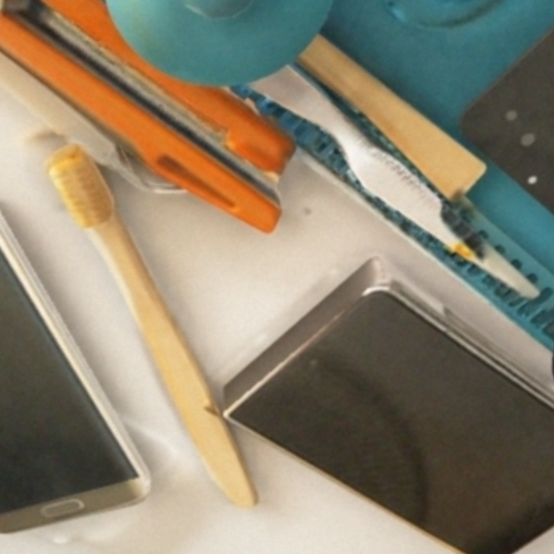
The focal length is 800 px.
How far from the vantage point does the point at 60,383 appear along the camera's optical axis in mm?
277

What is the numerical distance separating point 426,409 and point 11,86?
0.174m

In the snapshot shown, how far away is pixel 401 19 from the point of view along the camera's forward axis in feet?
0.699

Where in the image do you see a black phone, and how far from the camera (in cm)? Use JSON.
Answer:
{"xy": [406, 406], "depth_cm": 28.5}

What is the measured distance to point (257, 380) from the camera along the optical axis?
27.6 cm

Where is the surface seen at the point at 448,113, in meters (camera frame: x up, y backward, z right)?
(0.048, -0.231, 0.050)

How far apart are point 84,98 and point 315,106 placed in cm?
6.3

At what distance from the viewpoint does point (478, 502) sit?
0.318m

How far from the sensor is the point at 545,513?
0.325 m

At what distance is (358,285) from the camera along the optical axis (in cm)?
25.9

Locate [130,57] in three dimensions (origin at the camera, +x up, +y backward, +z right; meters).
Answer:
(0.058, -0.204, -0.039)

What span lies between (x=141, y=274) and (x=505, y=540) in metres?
0.185

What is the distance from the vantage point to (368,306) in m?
0.257

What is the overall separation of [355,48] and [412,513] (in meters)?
0.186

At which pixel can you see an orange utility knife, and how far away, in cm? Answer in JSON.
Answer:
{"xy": [122, 95], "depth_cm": 21.5}

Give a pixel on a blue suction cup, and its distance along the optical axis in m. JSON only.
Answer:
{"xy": [239, 13], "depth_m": 0.181}

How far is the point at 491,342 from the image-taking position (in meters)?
0.285

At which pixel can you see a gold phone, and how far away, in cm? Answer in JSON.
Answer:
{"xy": [7, 364], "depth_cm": 27.0}
